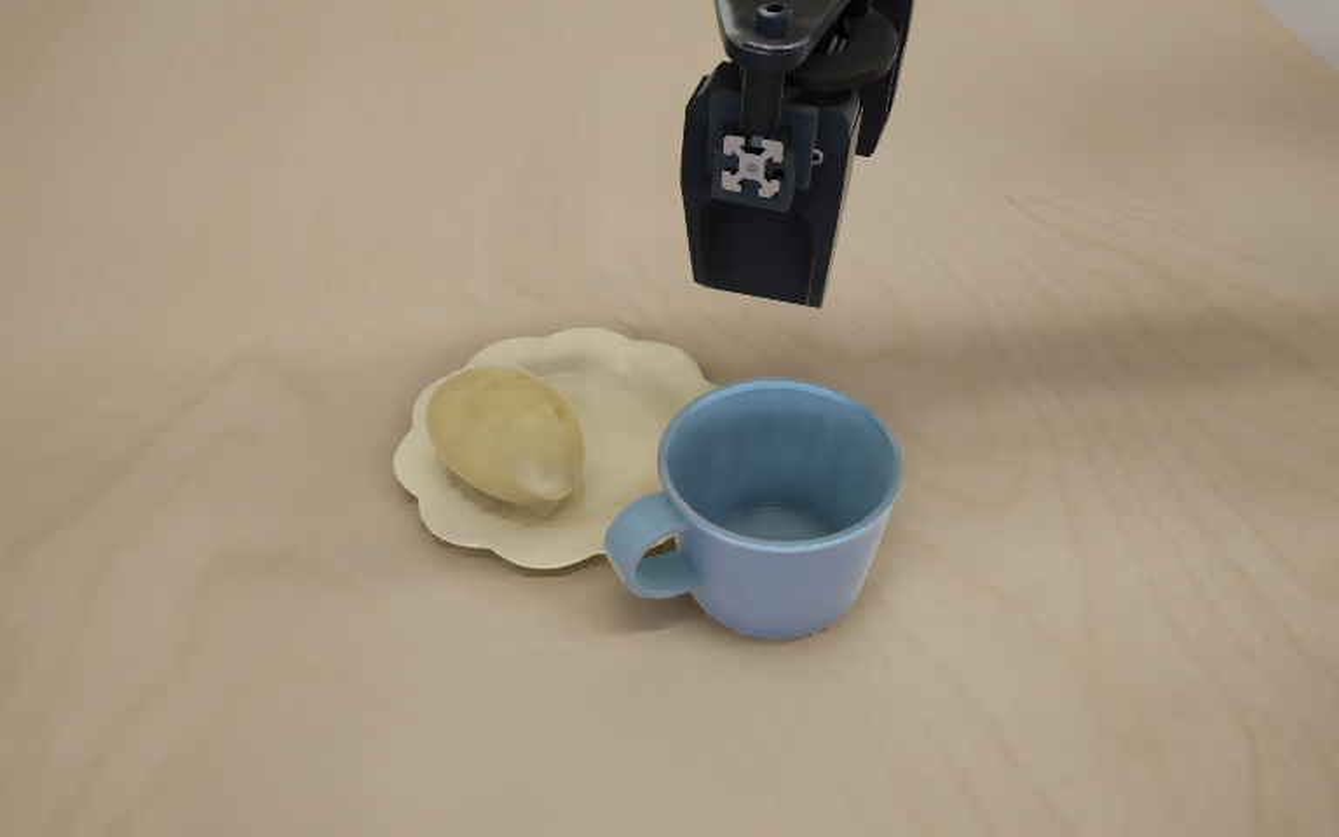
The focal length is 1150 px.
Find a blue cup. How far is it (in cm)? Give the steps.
Position in the image: (748, 532)
Endpoints: (712, 616), (804, 380)
Size in the image = √((804 - 712)² + (616 - 380)²) = 253 px
True size ≈ 6.3 cm
Distance from the camera = focal length × true size / size in the image = 1150 × 6.3 / 253 = 28.6 cm
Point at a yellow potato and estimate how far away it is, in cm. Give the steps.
Position in the image: (539, 457)
Endpoints: (434, 391), (581, 473)
Size in the image = √((581 - 434)² + (473 - 391)²) = 168 px
True size ≈ 4.6 cm
Distance from the camera = focal length × true size / size in the image = 1150 × 4.6 / 168 = 31.5 cm
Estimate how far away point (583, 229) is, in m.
0.418
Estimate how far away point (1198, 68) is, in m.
0.502
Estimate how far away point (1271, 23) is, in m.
0.534
